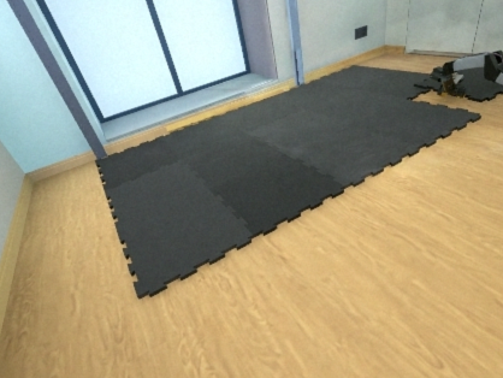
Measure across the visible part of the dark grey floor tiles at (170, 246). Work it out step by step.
True size ≈ 48.0 cm
Endpoints: (127, 267), (235, 217)
Apparent size = sqrt((235 - 127)^2 + (267 - 217)^2) = 119 px
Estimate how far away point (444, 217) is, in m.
1.113
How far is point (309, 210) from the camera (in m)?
1.298
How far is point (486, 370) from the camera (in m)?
0.705
